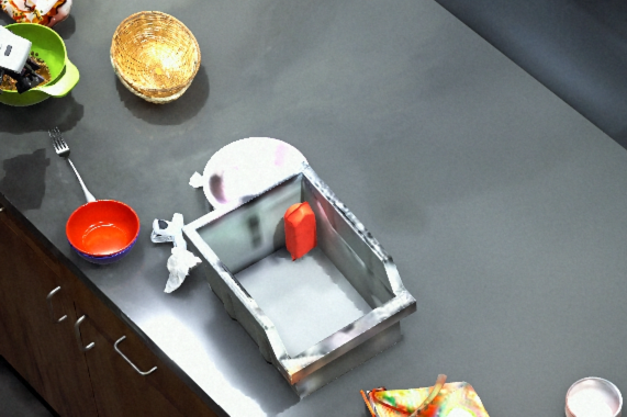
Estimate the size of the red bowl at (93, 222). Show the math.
Actual size ≈ 13.9 cm
Edges: (65, 228), (139, 228)
Size in the image = 139 − 65 = 74 px
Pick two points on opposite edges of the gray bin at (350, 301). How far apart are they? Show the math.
Actual size ≈ 37.9 cm
Edges: (251, 190), (356, 367)
Size in the image = √((356 − 251)² + (367 − 190)²) = 206 px
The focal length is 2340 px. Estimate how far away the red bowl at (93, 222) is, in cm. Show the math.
Distance from the camera = focal length × actual size ÷ size in the image = 2340 × 13.9 ÷ 74 = 439.5 cm
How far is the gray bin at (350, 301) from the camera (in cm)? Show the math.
Distance from the camera = focal length × actual size ÷ size in the image = 2340 × 37.9 ÷ 206 = 430.5 cm
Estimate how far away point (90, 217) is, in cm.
447.7
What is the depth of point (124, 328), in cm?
441.9
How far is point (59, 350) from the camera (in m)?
4.906
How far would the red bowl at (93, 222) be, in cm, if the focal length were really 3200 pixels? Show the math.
Distance from the camera = focal length × actual size ÷ size in the image = 3200 × 13.9 ÷ 74 = 601.1 cm
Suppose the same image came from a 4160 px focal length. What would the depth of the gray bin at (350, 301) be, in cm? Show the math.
Distance from the camera = focal length × actual size ÷ size in the image = 4160 × 37.9 ÷ 206 = 765.4 cm
